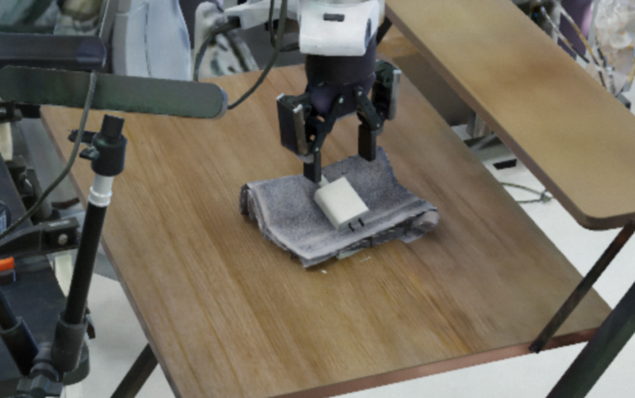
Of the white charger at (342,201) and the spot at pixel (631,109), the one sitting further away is the spot at pixel (631,109).
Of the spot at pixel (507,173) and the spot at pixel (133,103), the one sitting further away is the spot at pixel (507,173).
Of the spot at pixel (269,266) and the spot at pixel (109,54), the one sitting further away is the spot at pixel (109,54).
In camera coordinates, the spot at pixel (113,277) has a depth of 9.1 ft.
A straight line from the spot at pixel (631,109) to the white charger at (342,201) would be 6.2 ft long.
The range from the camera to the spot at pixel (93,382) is 9.0 ft.
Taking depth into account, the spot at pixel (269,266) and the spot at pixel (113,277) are 3.5 ft apart.
